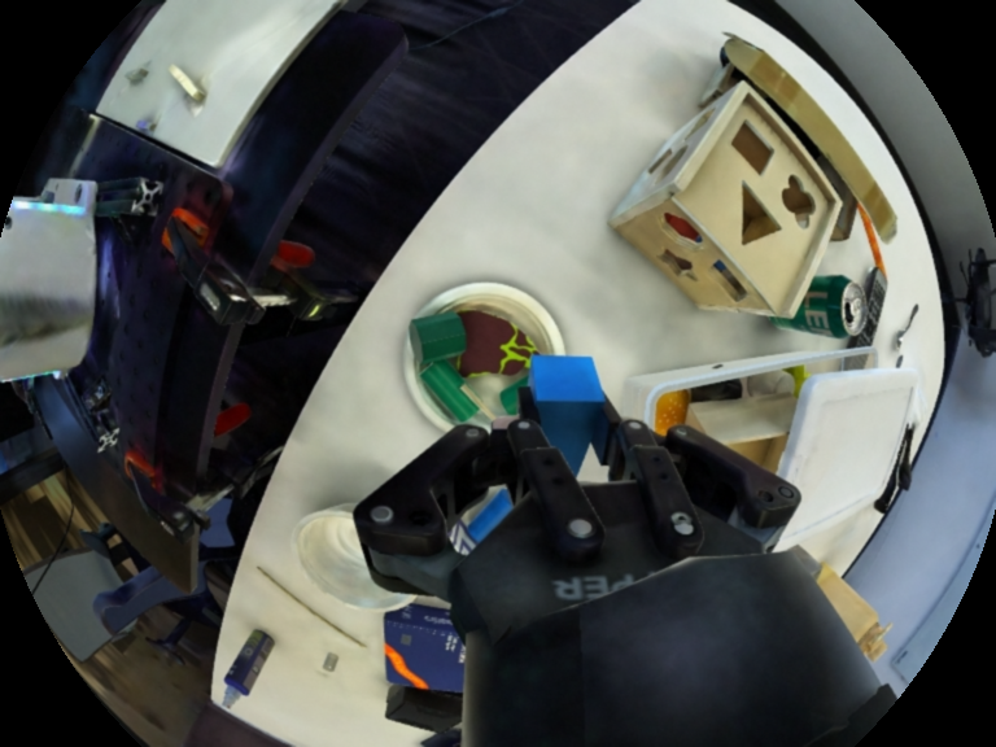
**Which horizontal and vertical shift centers the end effector on the cardboard box at x=828, y=142?**
Move the gripper 30.9 cm to the right and 22.9 cm up.

**Which horizontal and vertical shift centers the end effector on the white box lid at x=838, y=414?**
Move the gripper 30.3 cm to the right and 4.4 cm down.

**Which horizontal and vertical shift centers the end effector on the green cylinder at x=461, y=406?**
Move the gripper 6.2 cm to the left and 6.5 cm down.

**Which horizontal and vertical shift centers the end effector on the wooden shape sorter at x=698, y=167?**
Move the gripper 10.1 cm to the right and 13.7 cm up.

**What is the lateral distance, with direction, from the gripper tips to the plastic storage box at x=643, y=388?**
Maybe 9.2 cm to the right.

**Along the gripper's pointing direction, how far is the fingertip plane from the cardboard box at x=828, y=142?**
10.4 cm in the pointing direction.

